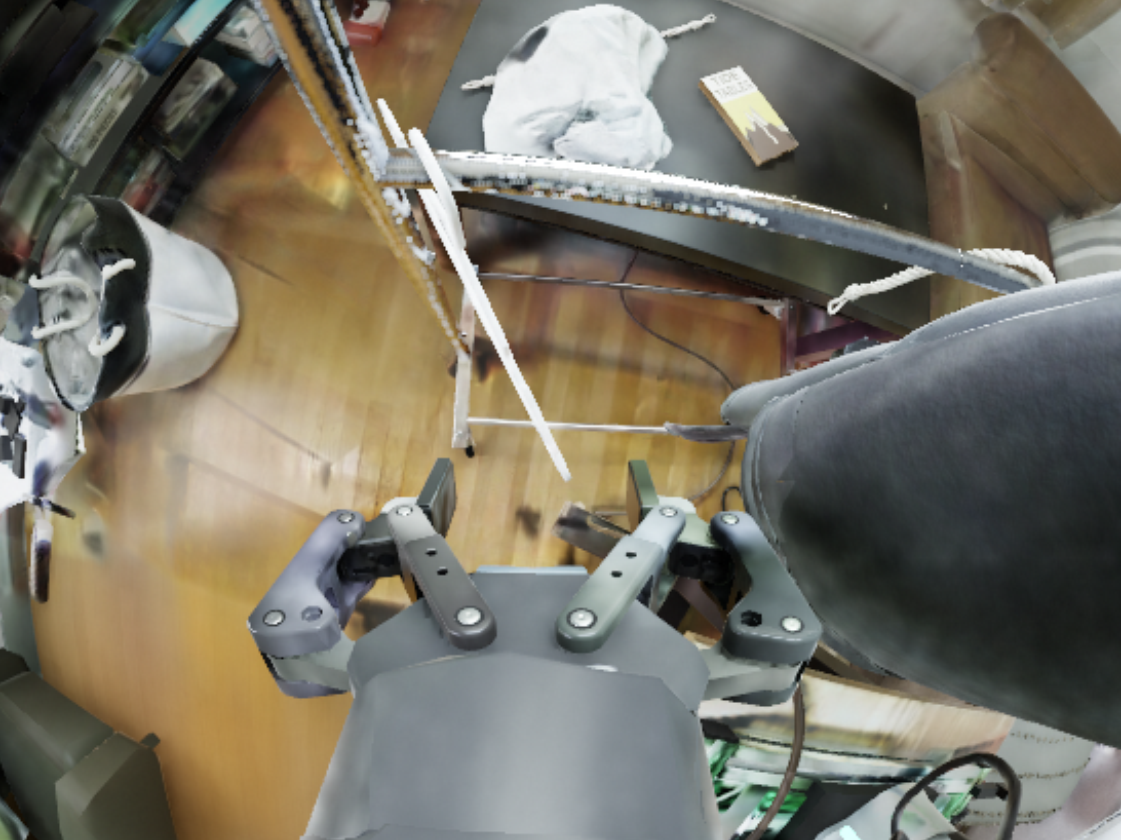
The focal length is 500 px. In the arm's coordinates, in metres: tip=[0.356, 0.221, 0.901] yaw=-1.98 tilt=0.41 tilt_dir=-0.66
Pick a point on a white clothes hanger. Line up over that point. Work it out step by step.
White clothes hanger: pixel (452, 220)
Where the gripper would land: (512, 427)
Error right in the picture ≈ -0.045 m
Error up in the picture ≈ 0.123 m
Picture right, in the arm's axes = (cos(yaw), sin(yaw)) = (cos(-1.98), sin(-1.98)) = (-0.398, -0.917)
Picture up, in the arm's axes = (-sin(yaw), cos(yaw)) = (0.917, -0.398)
Move = error right × picture right + error up × picture up = -0.045 × (-0.398, -0.917) + 0.123 × (0.917, -0.398) = (0.131, -0.008) m
Target = tip + move = (0.356, 0.221) + (0.131, -0.008) = (0.487, 0.213) m
Distance to move = √(0.131² + (-0.008)²) = 0.131 m
Already lined up (within 0.02 m)? 0.131 ≥ 0.02, so no
